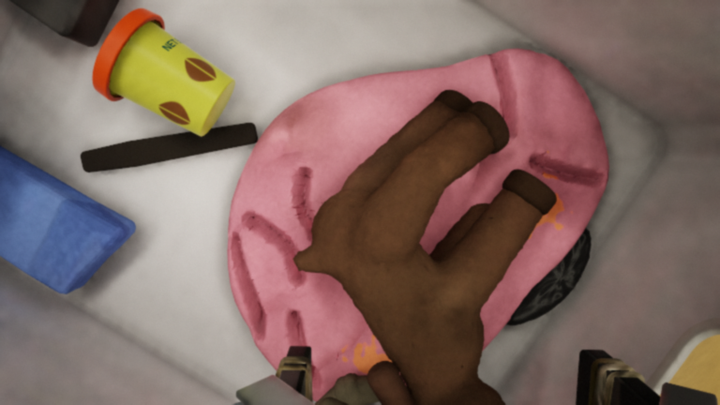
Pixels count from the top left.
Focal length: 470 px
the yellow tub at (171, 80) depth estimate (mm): 231
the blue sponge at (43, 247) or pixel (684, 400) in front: pixel (684, 400)
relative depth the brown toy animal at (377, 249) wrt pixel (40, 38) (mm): -65
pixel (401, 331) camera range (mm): 212
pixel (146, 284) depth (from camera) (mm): 283
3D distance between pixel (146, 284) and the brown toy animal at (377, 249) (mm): 160
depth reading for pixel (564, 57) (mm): 260
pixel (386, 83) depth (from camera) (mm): 254
